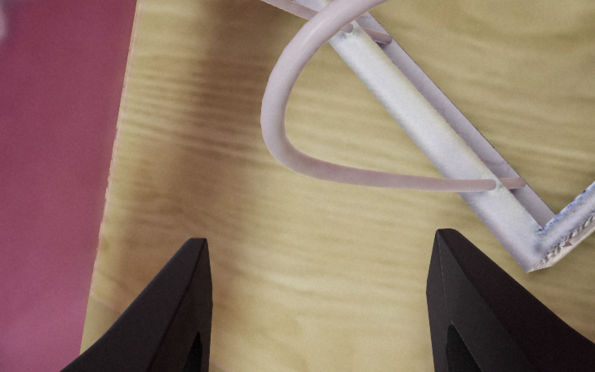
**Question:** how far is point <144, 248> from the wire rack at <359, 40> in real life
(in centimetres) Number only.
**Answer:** 20.9

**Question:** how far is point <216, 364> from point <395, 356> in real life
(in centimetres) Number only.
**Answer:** 11.7

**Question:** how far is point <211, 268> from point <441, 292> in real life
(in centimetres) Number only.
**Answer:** 30.0

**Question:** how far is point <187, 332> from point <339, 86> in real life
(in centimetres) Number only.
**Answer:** 26.7

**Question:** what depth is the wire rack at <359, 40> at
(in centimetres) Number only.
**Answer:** 29.1

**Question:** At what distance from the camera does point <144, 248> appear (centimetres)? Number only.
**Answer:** 42.2

